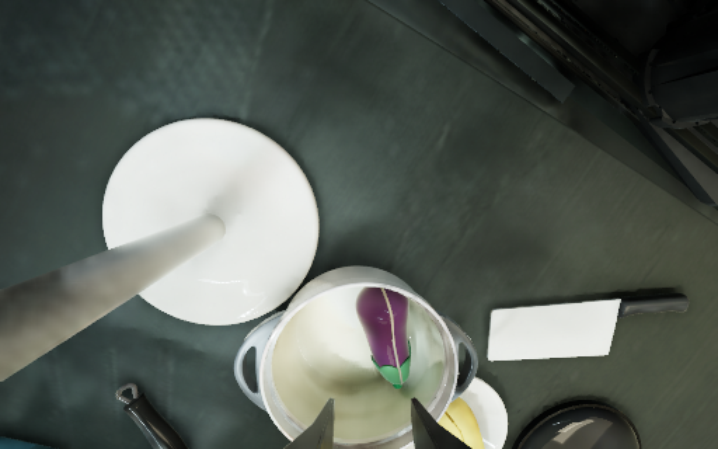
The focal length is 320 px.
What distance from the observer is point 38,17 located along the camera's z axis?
0.634 feet

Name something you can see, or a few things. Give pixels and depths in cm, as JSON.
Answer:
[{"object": "toy spoon", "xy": [140, 406], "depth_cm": 22.9}, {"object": "toy eggplant", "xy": [394, 347], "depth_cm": 21.1}, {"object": "white round stand", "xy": [208, 188], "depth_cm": 20.6}, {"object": "toy cleaver", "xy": [530, 331], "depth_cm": 25.1}]

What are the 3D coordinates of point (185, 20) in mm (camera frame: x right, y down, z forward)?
(-107, -126, 200)

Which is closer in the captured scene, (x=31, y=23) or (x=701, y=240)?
(x=31, y=23)

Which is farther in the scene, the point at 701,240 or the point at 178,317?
the point at 701,240

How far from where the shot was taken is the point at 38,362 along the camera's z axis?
23.1 cm

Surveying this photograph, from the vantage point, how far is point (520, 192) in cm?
23.6

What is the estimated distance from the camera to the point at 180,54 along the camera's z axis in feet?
0.665

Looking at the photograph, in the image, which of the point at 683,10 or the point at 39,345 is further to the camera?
the point at 683,10

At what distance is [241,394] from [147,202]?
156 millimetres

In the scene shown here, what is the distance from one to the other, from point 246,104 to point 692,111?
27.8 centimetres

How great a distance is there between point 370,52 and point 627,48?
0.547 feet

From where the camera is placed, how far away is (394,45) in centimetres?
21.2

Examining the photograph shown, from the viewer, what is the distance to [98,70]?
0.201m

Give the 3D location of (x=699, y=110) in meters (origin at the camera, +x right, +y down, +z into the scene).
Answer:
(0.204, -0.068, 0.194)

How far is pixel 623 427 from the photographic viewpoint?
26.7cm

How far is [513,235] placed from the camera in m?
0.242

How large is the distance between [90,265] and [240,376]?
4.72 inches
